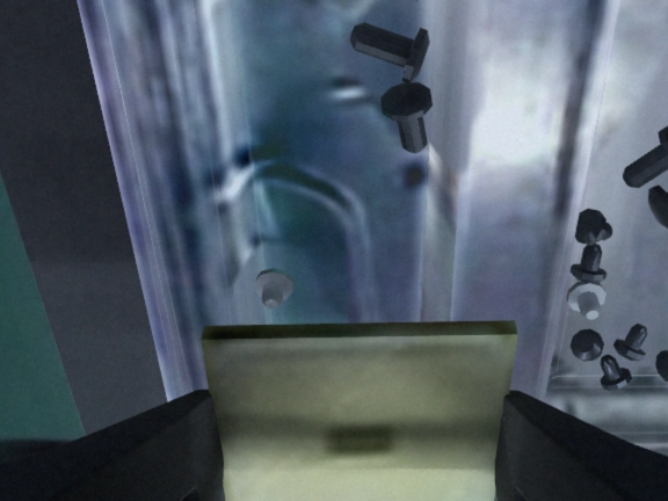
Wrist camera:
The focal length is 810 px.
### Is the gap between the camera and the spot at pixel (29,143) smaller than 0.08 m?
No

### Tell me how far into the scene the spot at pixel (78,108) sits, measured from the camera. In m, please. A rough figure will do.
Approx. 0.13 m

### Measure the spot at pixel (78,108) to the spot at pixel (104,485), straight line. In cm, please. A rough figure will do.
Approx. 7 cm

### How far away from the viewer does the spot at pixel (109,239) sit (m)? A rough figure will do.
Approx. 0.14 m

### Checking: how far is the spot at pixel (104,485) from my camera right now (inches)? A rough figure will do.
Approx. 3 in

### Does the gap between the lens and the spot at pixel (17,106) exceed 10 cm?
Yes

